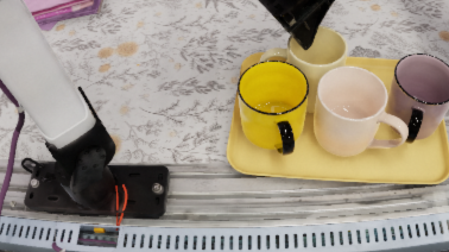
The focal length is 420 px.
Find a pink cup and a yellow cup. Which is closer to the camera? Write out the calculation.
Pink cup: at (335, 117), depth ~ 46.8 cm
Yellow cup: at (286, 89), depth ~ 56.8 cm
Depths: 46.8 < 56.8
Closer: pink cup
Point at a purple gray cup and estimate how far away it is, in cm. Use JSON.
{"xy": [415, 86], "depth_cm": 55.5}
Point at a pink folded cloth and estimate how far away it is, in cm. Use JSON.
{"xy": [55, 0], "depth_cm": 79.5}
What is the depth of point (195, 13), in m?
0.775
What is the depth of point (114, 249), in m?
0.482
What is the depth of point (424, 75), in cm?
53.5
